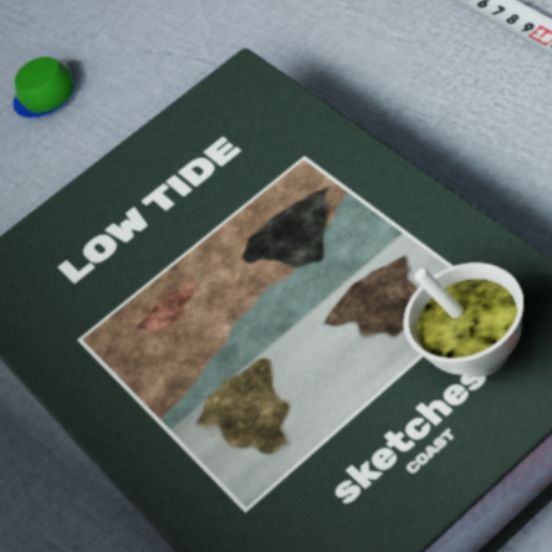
**Question:** Which is the more distant of the green toy and the dark green book?
**Answer:** The green toy

**Question:** What would you say the width of the small white bowl is? Roughly is fine.
**Answer:** About 4 centimetres

**Question:** What gripper opening do I need for the green toy? Roughly is fine.
**Answer:** About 3 centimetres

